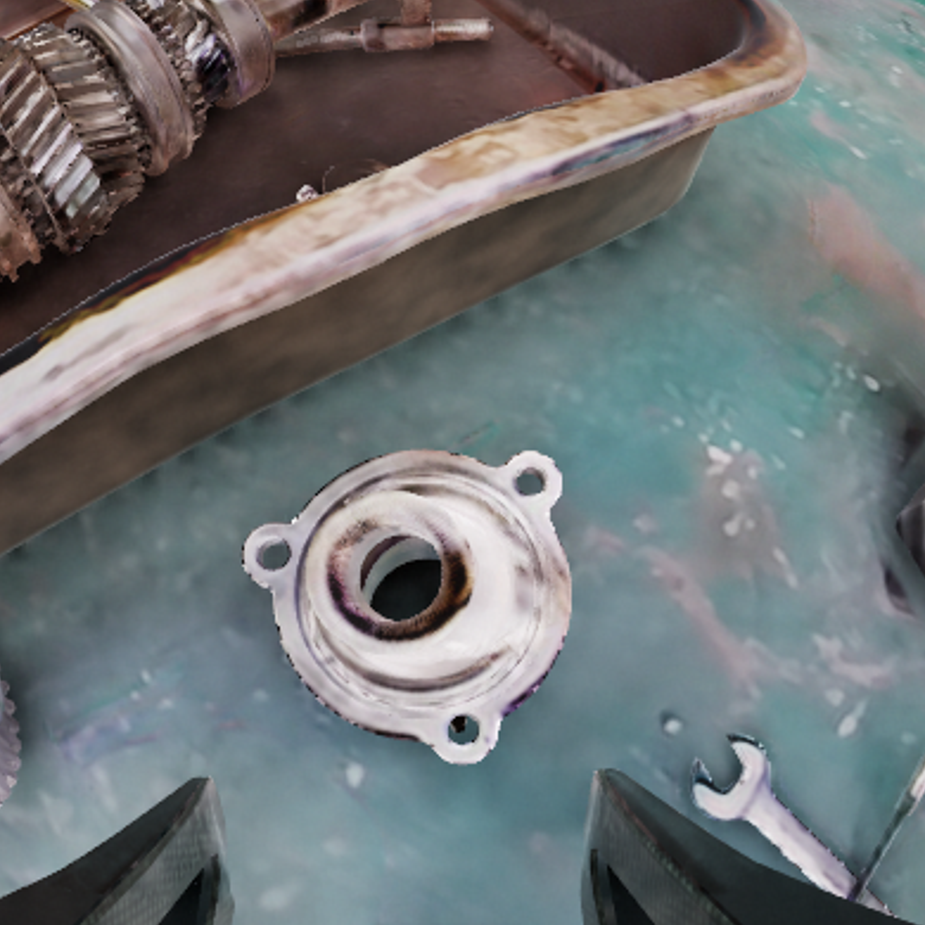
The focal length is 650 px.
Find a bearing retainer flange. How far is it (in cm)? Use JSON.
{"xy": [406, 684], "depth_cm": 15.3}
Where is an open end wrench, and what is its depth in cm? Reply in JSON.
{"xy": [762, 814], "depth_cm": 17.4}
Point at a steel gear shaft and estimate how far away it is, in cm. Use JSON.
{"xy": [107, 119], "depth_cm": 21.4}
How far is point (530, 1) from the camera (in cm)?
32.1
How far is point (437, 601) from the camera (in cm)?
11.8
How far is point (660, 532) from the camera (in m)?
0.22
